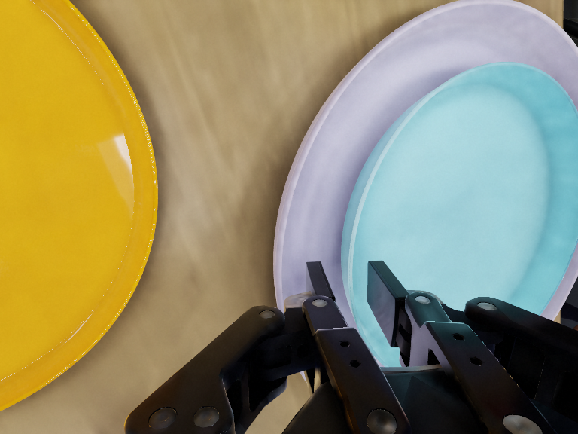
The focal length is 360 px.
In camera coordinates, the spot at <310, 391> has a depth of 5 inches.
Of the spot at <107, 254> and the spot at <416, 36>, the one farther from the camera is the spot at <416, 36>.
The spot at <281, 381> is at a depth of 5 inches.
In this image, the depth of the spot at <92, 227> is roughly 5 inches.
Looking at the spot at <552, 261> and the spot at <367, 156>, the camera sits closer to the spot at <367, 156>.
